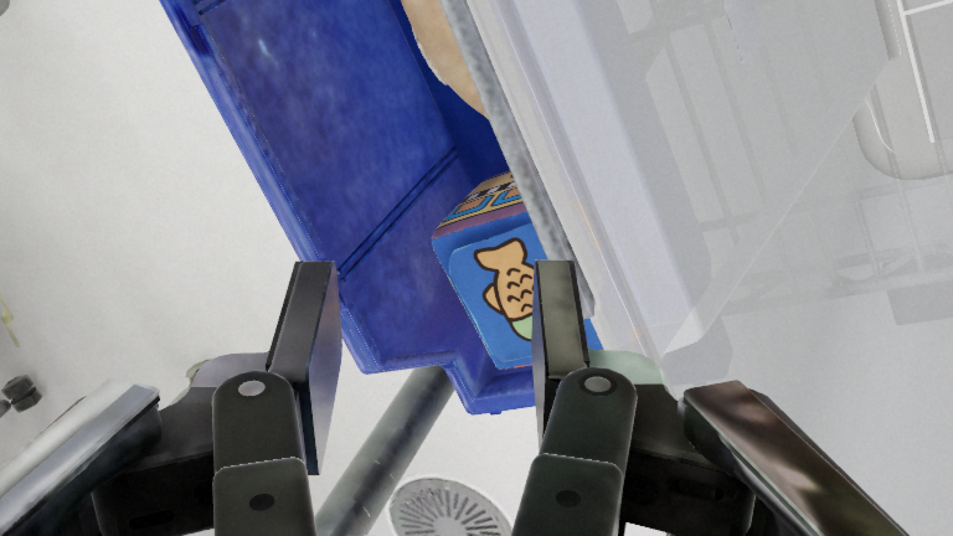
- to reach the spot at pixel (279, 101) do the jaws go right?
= nope
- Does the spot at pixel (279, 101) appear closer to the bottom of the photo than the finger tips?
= nope
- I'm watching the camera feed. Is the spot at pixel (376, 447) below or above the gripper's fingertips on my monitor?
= below
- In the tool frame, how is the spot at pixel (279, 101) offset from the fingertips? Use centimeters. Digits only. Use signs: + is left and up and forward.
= [+7.5, -5.4, +24.9]
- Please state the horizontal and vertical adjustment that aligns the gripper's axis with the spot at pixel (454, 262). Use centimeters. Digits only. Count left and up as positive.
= [+0.2, -13.3]
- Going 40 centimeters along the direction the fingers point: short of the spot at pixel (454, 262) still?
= nope
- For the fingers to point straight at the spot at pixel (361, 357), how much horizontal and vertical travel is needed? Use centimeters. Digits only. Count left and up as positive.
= [+4.3, -16.1]
